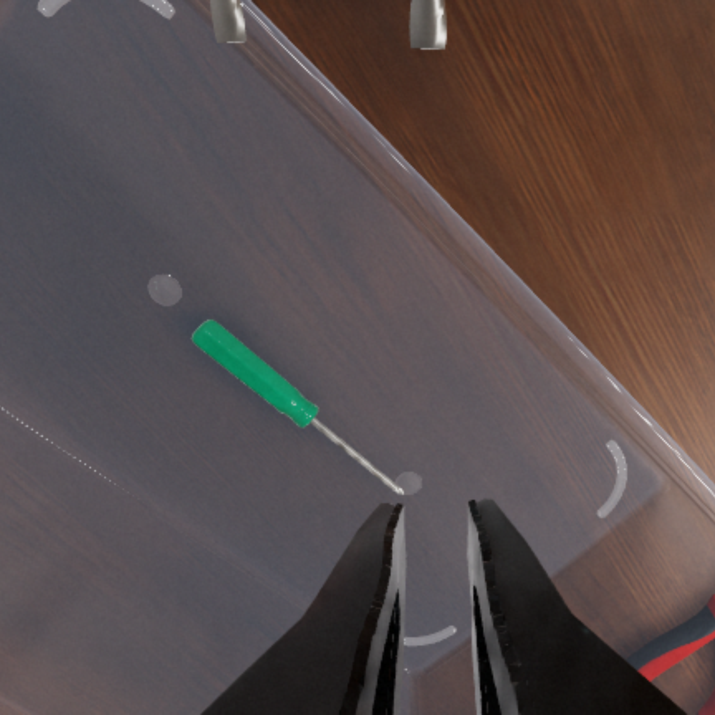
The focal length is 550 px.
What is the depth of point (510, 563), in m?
0.070
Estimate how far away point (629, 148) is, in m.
0.189
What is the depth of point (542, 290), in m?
0.206
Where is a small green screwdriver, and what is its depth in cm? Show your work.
Position in the image: (290, 404)
Opposite edges: (198, 327), (402, 490)
Span in pixels = √((402 − 198)² + (490 − 327)²) = 261 px
Real span ≈ 10.1 cm
Distance = focal length × real span / span in pixels = 550 × 10.1 / 261 = 21.3 cm
